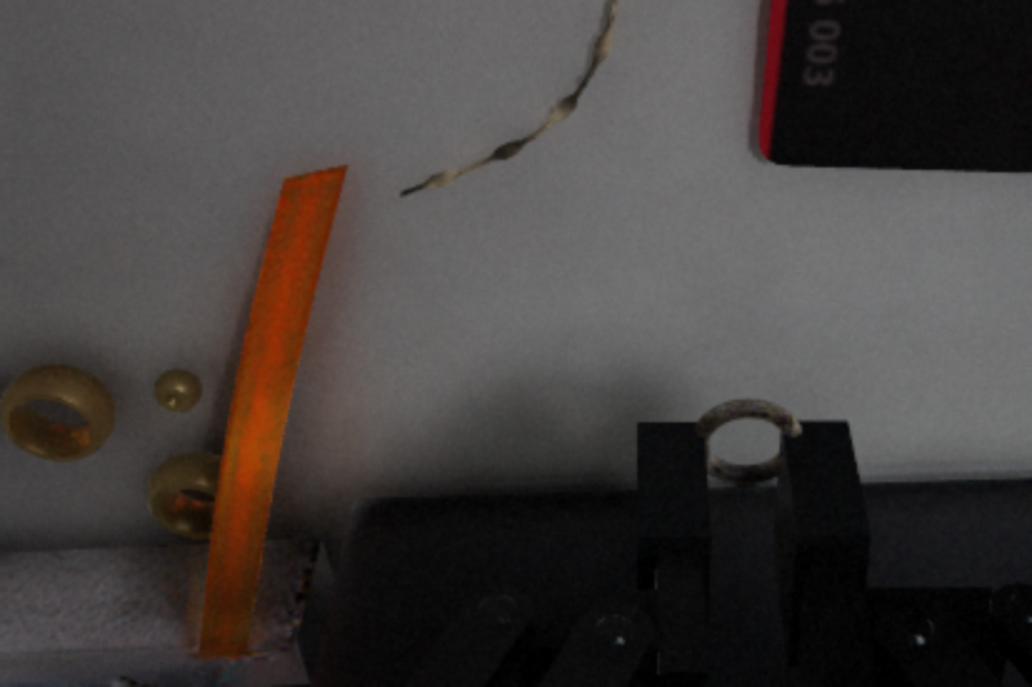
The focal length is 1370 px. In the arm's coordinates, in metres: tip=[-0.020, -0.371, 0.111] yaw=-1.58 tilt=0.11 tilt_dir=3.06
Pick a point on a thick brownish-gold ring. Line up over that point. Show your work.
Thick brownish-gold ring: pixel (36, 435)
Where the gripper would land: (728, 294)
Offset right in the picture ≈ -0.091 m
Offset up in the picture ≈ -0.022 m
Picture right, in the arm's axes = (cos(yaw), sin(yaw)) = (cos(-1.58), sin(-1.58)) = (-0.009, -1.000)
Picture up, in the arm's axes = (-sin(yaw), cos(yaw)) = (1.000, -0.009)
Move = offset right * picture right + offset up * picture up = -0.091 * (-0.009, -1.000) + (-0.022) * (1.000, -0.009) = (-0.021, 0.091) m
New position = tip + move = (-0.020, -0.371) + (-0.021, 0.091) = (-0.041, -0.280) m
Distance to move = sqrt((-0.021)^2 + 0.091^2) = 0.093 m
Lined up before the move (within 0.02 m)? 0.093 >= 0.02, so no
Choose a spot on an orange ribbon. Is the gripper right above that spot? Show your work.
Orange ribbon: pixel (271, 306)
Where the gripper would land: (728, 294)
Offset right in the picture ≈ -0.056 m
Offset up in the picture ≈ 0.000 m
Picture right, in the arm's axes = (cos(yaw), sin(yaw)) = (cos(-1.58), sin(-1.58)) = (-0.009, -1.000)
Picture up, in the arm's axes = (-sin(yaw), cos(yaw)) = (1.000, -0.009)
Move = offset right * picture right + offset up * picture up = -0.056 * (-0.009, -1.000) + 0.000 * (1.000, -0.009) = (0.001, 0.056) m
New position = tip + move = (-0.020, -0.371) + (0.001, 0.056) = (-0.019, -0.315) m
Distance to move = sqrt(0.001^2 + 0.056^2) = 0.056 m
Lined up (within 0.02 m)? 0.056 >= 0.02, so no
